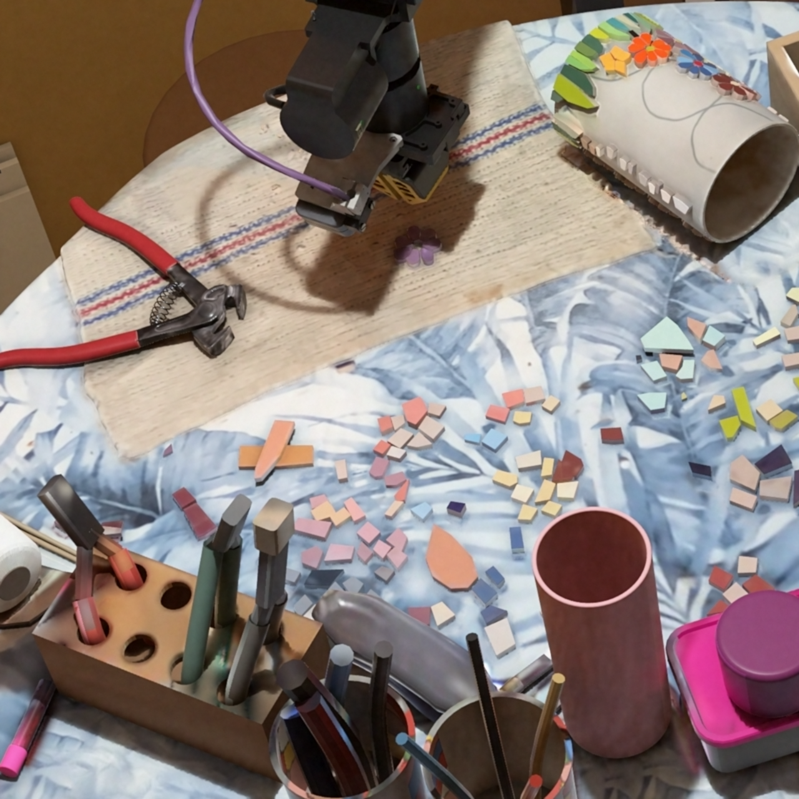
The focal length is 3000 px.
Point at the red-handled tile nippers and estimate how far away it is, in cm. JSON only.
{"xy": [153, 253], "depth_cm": 227.2}
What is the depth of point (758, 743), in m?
1.926
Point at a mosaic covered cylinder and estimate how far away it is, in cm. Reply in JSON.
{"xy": [661, 95], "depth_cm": 217.6}
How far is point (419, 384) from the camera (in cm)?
218.2
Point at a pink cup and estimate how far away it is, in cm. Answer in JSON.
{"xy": [632, 697], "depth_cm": 191.2}
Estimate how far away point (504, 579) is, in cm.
206.6
